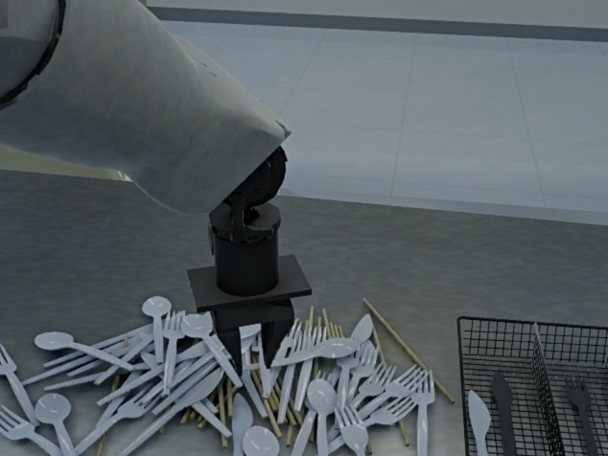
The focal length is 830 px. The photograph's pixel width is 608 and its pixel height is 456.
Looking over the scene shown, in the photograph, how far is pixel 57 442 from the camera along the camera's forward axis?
832mm

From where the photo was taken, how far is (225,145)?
55.4 centimetres

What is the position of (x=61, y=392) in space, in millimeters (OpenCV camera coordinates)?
(-259, 176, 900)

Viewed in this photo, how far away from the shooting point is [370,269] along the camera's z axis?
44.72 inches

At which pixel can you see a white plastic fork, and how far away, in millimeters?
(104,427), 830 millimeters

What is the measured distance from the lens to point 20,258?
115.5cm

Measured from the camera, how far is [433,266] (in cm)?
114.4

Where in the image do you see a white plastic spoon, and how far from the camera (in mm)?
[48,406], 875 mm

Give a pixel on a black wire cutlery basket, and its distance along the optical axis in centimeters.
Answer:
[500,396], 88.8 centimeters

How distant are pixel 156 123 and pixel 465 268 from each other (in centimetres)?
74.9

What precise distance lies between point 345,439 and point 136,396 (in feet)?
0.76

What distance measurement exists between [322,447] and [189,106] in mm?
428

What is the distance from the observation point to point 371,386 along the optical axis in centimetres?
90.2

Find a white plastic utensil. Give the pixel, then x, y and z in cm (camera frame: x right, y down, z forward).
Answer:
[310, 418], at (0.7, 19.2, 83.9)

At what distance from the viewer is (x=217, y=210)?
0.73 m

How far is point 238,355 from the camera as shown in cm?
75.9

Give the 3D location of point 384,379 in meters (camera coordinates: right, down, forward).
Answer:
(0.089, 0.168, 0.911)

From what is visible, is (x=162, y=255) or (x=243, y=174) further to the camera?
(x=162, y=255)

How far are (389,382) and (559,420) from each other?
0.18m

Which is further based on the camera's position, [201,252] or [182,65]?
[201,252]

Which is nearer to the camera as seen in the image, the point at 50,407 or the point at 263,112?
the point at 263,112
